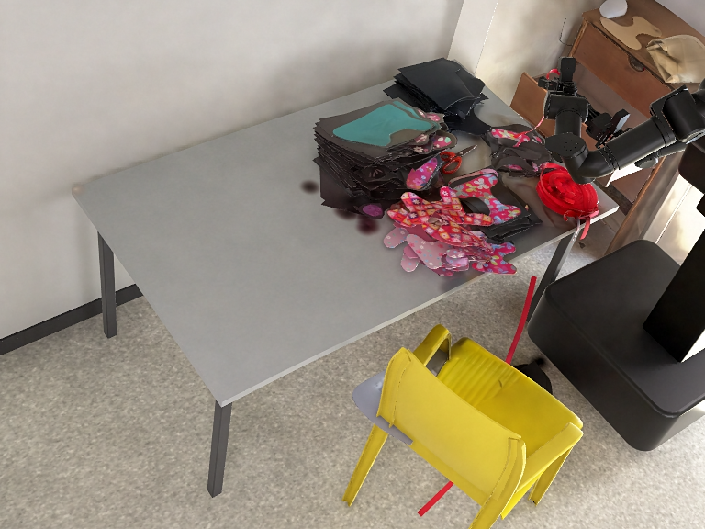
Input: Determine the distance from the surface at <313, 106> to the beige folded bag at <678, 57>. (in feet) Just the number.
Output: 4.3
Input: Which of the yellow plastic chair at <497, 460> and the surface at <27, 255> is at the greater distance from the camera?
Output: surface at <27, 255>
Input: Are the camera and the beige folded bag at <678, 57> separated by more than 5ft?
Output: yes
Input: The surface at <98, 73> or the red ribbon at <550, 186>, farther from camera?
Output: red ribbon at <550, 186>
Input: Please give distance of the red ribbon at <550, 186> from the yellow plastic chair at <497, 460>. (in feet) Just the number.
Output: 3.4
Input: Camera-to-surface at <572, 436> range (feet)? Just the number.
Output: 8.5
